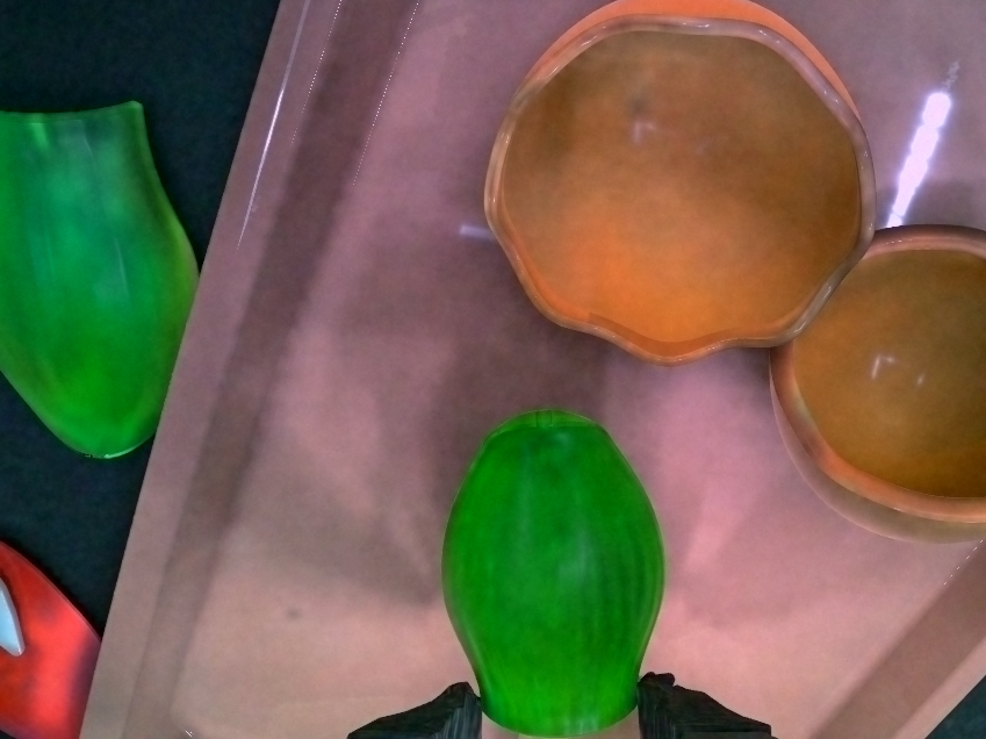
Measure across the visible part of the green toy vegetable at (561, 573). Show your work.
Physical size ≈ 3.4 cm
Edges: (441, 573), (665, 573)
Size in the image = 665 - 441 = 224 px
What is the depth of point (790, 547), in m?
0.154
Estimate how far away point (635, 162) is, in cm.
11.7
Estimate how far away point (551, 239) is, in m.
0.109
